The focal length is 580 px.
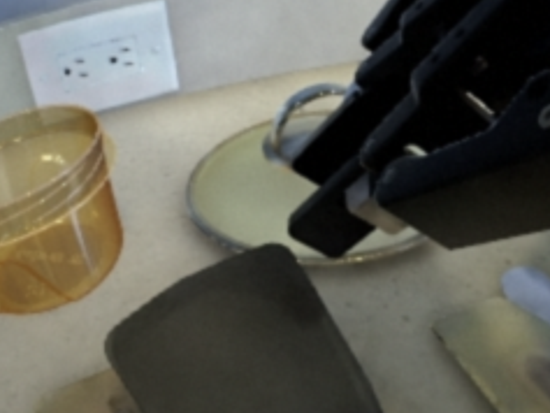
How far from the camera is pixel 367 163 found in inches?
6.10

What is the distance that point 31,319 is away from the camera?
0.971 ft

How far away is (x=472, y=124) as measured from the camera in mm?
146

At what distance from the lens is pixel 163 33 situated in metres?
0.461

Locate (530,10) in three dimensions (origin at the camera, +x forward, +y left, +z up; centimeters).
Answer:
(12.6, -6.0, 5.0)

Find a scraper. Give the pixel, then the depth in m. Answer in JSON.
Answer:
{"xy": [546, 365], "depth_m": 0.223}

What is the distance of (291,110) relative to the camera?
12.97 inches

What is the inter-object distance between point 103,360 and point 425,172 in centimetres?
20.0

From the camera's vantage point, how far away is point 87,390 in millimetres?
237

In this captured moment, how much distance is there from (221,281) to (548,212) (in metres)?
0.127

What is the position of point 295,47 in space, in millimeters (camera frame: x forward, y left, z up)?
(501, -16, 141)

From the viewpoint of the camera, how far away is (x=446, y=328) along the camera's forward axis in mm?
254

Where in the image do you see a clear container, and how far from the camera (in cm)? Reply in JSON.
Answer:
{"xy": [3, 228], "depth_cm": 25.1}

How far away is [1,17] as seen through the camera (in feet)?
1.426
